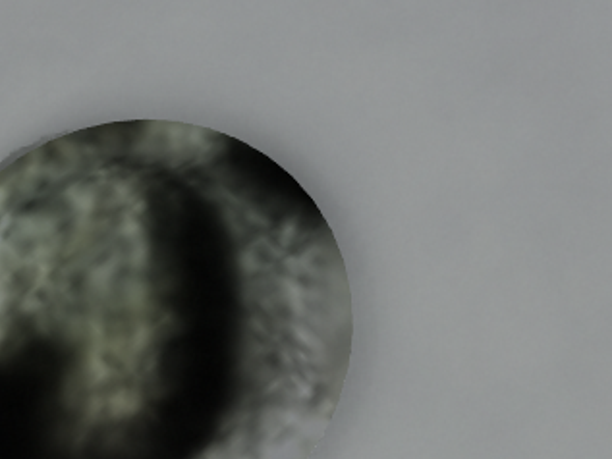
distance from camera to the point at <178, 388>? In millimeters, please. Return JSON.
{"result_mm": 144}
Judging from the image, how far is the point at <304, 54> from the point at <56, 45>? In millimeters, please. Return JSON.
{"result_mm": 34}
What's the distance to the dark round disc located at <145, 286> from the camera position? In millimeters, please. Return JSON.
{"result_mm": 149}
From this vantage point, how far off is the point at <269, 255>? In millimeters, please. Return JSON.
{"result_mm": 151}
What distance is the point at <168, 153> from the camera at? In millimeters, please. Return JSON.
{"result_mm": 159}
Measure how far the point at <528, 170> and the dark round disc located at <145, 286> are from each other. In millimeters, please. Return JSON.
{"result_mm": 49}
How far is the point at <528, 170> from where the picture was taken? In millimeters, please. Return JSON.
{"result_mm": 157}
